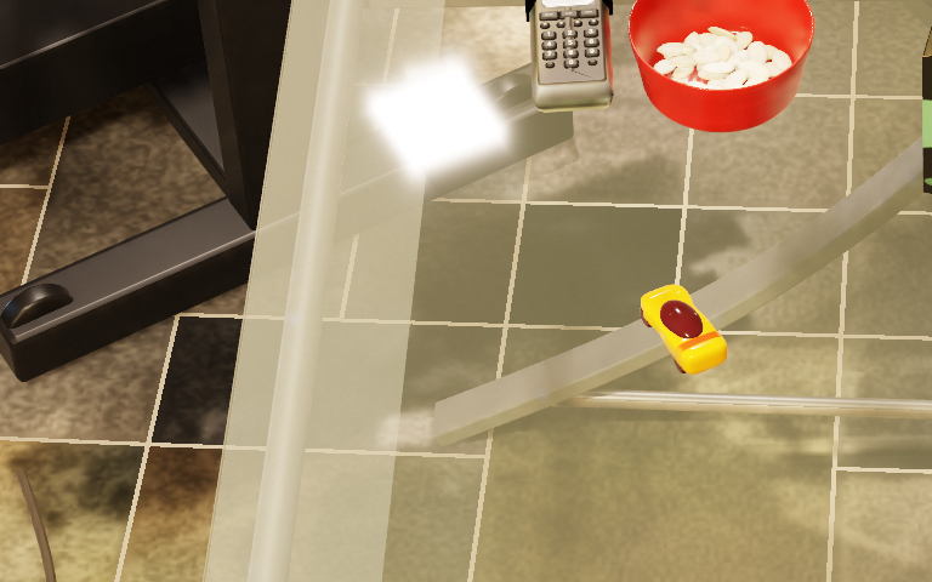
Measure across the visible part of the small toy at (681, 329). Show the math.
True span ≈ 2.9 cm
Edge pixels: (664, 343), (702, 315)
Span in the image = √((702 − 664)² + (343 − 315)²) = 47 px
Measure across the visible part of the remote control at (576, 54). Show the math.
True span ≈ 5.0 cm
Edge pixels: (530, 56), (611, 53)
Span in the image = √((611 − 530)² + (56 − 53)²) = 81 px
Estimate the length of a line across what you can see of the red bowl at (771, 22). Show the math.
True span ≈ 10.5 cm
Edge pixels: (638, 66), (804, 66)
Span in the image = 804 − 638 = 166 px
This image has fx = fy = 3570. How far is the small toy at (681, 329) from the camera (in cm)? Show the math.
Depth = focal length × true span ÷ span in the image = 3570 × 2.9 ÷ 47 = 220.3 cm
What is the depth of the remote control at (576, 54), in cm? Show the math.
Depth = focal length × true span ÷ span in the image = 3570 × 5.0 ÷ 81 = 220.4 cm
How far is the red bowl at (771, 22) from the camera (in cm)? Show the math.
Depth = focal length × true span ÷ span in the image = 3570 × 10.5 ÷ 166 = 225.8 cm
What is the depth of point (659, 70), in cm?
230.4
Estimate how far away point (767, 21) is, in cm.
231.6
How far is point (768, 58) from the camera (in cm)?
231.0
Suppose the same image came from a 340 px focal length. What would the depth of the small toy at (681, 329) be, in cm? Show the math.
Depth = focal length × true span ÷ span in the image = 340 × 2.9 ÷ 47 = 21.0 cm
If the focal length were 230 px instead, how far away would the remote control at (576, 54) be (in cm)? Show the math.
Depth = focal length × true span ÷ span in the image = 230 × 5.0 ÷ 81 = 14.2 cm
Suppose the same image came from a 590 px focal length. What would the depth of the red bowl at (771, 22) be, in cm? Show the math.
Depth = focal length × true span ÷ span in the image = 590 × 10.5 ÷ 166 = 37.3 cm
